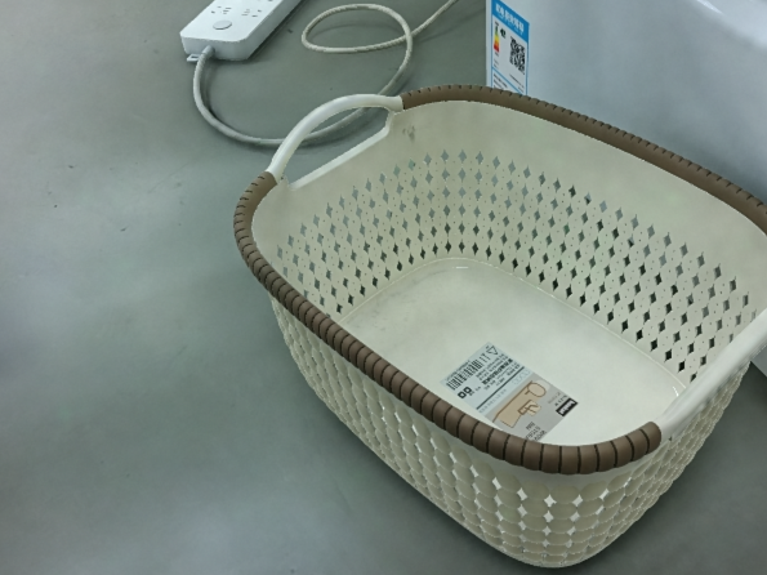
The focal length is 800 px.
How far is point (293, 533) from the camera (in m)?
0.49
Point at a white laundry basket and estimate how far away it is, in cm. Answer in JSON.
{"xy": [536, 419], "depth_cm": 52.8}
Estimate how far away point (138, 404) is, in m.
0.57
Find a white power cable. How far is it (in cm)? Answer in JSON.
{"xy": [449, 5], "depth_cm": 97.6}
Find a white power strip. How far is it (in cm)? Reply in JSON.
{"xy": [224, 36], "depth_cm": 93.7}
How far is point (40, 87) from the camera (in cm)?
93.9
